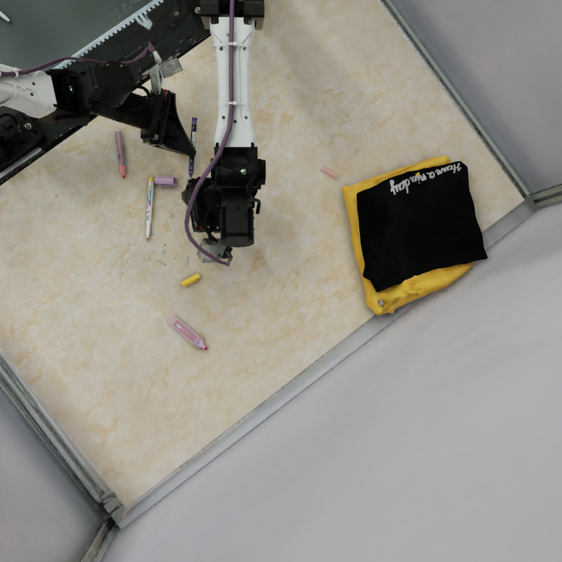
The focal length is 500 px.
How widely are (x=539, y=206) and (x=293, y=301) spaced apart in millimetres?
595

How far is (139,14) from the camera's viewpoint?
42.58 inches

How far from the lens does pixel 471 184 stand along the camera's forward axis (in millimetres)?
1121

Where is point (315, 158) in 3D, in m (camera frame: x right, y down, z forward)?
(0.075, -0.268, 1.097)

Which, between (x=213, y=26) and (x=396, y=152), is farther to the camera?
(x=396, y=152)

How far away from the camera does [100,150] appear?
1.064 meters

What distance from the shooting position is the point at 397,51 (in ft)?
3.658

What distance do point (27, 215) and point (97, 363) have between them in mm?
342

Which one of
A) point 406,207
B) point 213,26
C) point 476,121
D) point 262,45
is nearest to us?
point 213,26

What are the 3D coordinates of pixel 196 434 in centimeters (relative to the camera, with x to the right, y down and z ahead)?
(-18.1, 32.7, 106.6)

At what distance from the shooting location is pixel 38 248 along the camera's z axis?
1.051 metres

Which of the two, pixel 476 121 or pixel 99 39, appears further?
pixel 476 121

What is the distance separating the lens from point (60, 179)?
1.057m

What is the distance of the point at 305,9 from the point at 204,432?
94.7 cm

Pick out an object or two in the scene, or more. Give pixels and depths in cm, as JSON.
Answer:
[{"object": "black cloth", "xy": [432, 202], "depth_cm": 103.7}, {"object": "yellow cloth", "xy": [381, 304], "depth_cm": 104.9}, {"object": "pink marker", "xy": [180, 324], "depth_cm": 105.4}]

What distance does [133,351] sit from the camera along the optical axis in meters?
1.060

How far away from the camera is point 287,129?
1094mm

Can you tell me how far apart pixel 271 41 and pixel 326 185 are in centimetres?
33.8
